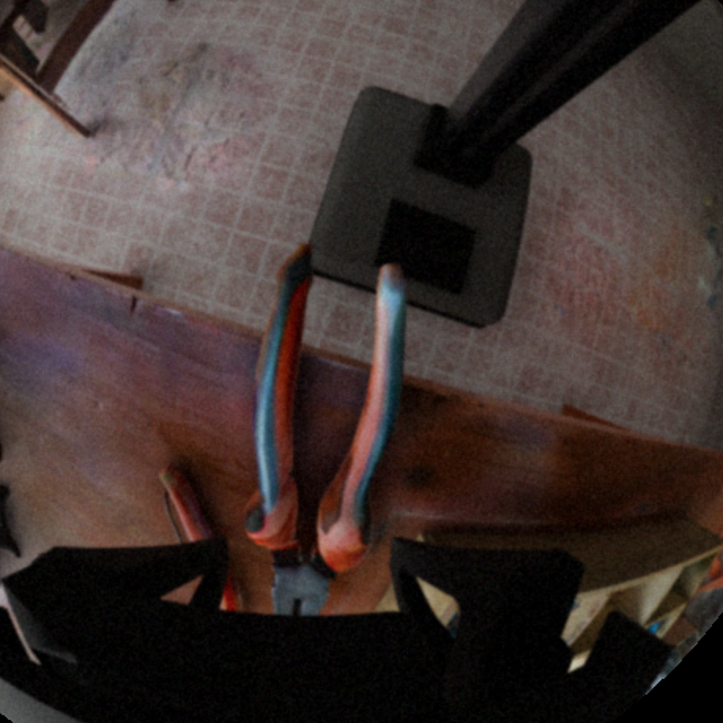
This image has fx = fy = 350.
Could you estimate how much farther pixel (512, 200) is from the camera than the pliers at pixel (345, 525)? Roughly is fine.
Pixel (512, 200) is 23in farther back.

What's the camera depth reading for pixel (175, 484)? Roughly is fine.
About 5in.

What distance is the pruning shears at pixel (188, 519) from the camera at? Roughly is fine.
5in or so.

